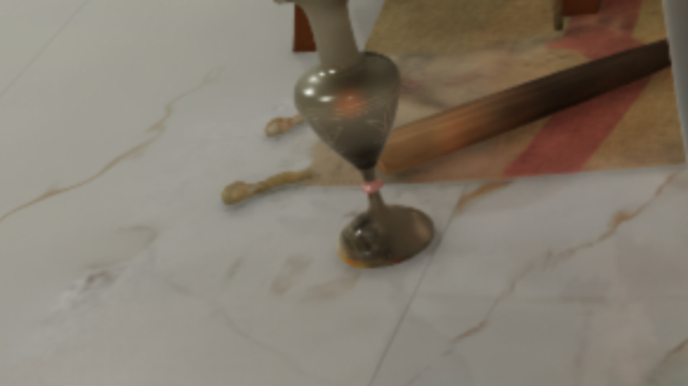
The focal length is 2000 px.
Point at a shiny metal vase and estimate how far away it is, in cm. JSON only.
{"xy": [364, 83], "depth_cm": 156.5}
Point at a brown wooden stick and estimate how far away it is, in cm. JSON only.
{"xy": [646, 57], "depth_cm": 177.6}
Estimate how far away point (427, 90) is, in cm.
189.2
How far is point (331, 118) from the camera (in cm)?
157.2
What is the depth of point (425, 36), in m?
2.00
